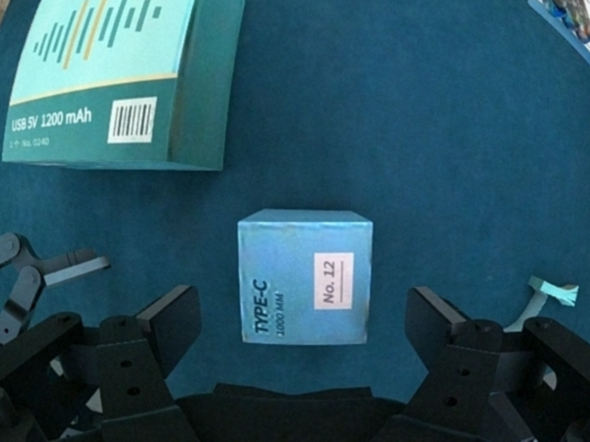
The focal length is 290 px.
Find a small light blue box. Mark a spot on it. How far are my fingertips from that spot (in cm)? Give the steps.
Where the fingertips would meet: at (302, 307), depth ≈ 11.3 cm
Small light blue box: at (313, 250), depth ≈ 14.3 cm
Ahead = object depth − fingertip depth = 14.3 − 11.3 = 3.0 cm
Right of the fingertips ≈ 0.5 cm
Down from the fingertips ≈ -1.9 cm
Total distance = √(ahead² + right² + down²) = √(3.0² + 0.5² + (-1.9)²) = 3.6 cm
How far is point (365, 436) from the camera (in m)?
0.033
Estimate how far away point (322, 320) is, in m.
0.144
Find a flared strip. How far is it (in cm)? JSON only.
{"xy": [569, 295], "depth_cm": 21.0}
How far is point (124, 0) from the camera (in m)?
0.122
